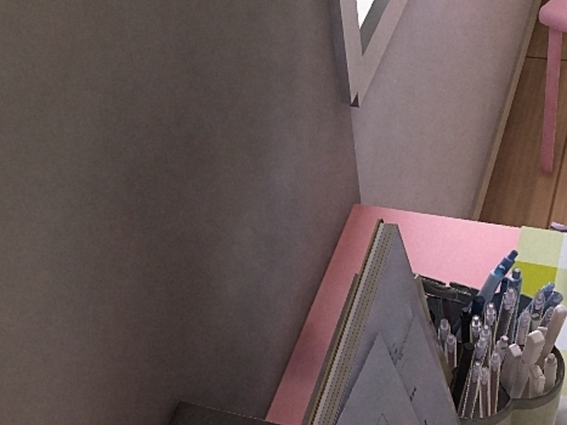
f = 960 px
Measured from the camera, the spot at (480, 128) is 2.03 meters away.
The camera sees the pen at (523, 369) at a depth of 0.80 meters.
The camera is separated from the spot at (204, 131) by 0.73 meters.
As far as I can tell, the spot at (469, 208) is 2.05 meters from the camera.
Between the spot at (54, 114) and the spot at (369, 86), the lens is nearest to the spot at (54, 114).
